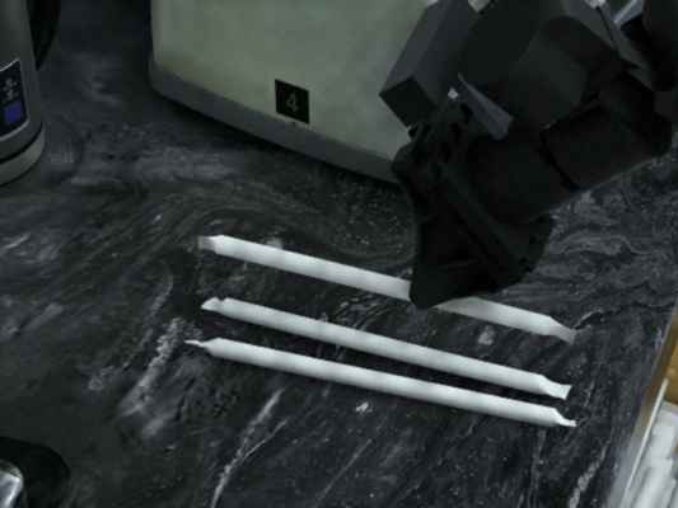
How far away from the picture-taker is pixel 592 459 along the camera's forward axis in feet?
5.086

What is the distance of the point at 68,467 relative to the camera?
4.968ft

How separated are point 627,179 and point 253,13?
0.266 meters

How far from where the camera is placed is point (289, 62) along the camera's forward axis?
5.646 feet

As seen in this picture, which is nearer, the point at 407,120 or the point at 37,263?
the point at 407,120

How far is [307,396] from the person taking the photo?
1.594m

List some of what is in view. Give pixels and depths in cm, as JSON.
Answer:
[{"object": "wrapped straw", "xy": [361, 282], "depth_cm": 161.3}]

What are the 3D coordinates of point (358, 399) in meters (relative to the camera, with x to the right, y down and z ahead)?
(0.011, 0.086, 1.592)

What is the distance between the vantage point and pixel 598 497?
60.10 inches

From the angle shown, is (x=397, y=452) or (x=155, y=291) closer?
(x=397, y=452)

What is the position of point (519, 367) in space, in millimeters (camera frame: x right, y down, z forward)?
(108, 68, 1611)

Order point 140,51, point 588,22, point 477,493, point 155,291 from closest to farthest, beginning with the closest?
point 588,22
point 477,493
point 155,291
point 140,51

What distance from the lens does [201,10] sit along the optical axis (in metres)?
1.741

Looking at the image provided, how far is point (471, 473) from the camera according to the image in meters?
1.543

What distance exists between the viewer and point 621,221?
1714 mm

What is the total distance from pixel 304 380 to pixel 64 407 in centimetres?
14.4

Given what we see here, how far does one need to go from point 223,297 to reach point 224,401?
9.4 cm

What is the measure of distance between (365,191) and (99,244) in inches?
6.96
